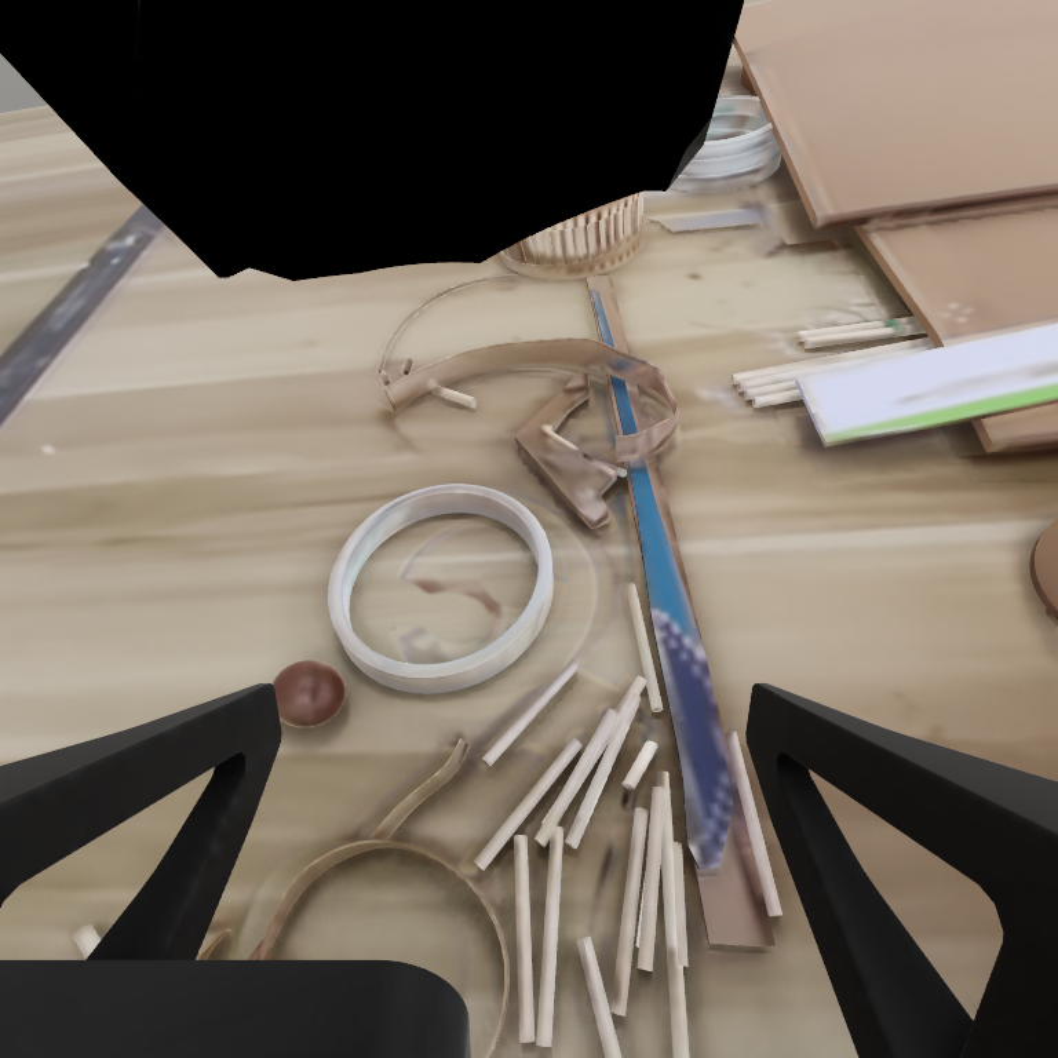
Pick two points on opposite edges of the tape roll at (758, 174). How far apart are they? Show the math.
Real span ≈ 7.5 cm
Edge pixels: (678, 189), (779, 164)
Span in the image = √((779 - 678)² + (189 - 164)²) = 104 px
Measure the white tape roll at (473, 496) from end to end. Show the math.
Real span ≈ 9.0 cm
Edge pixels: (340, 639), (546, 536)
Span in the image = √((546 - 340)² + (639 - 536)²) = 230 px
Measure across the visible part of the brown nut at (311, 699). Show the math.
Real span ≈ 2.3 cm
Edge pixels: (304, 660), (316, 725)
Span in the image = √((316 - 304)² + (725 - 660)²) = 66 px
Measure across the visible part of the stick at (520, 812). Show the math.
Real span ≈ 4.7 cm
Edge pixels: (478, 866), (578, 741)
Span in the image = √((578 - 478)² + (866 - 741)²) = 160 px
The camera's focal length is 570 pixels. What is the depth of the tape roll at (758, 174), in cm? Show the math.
Depth = focal length · real span / span in the image = 570 · 7.5 / 104 = 41.1 cm
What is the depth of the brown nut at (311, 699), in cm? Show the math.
Depth = focal length · real span / span in the image = 570 · 2.3 / 66 = 19.9 cm
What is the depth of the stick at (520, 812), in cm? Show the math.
Depth = focal length · real span / span in the image = 570 · 4.7 / 160 = 16.7 cm
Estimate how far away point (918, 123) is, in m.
0.37
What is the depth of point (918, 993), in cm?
8.1
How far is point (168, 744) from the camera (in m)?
0.09
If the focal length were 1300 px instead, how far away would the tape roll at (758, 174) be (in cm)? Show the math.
Depth = focal length · real span / span in the image = 1300 · 7.5 / 104 = 93.8 cm
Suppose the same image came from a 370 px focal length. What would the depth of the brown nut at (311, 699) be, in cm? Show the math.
Depth = focal length · real span / span in the image = 370 · 2.3 / 66 = 12.9 cm
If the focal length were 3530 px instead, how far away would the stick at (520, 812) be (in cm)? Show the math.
Depth = focal length · real span / span in the image = 3530 · 4.7 / 160 = 103.7 cm
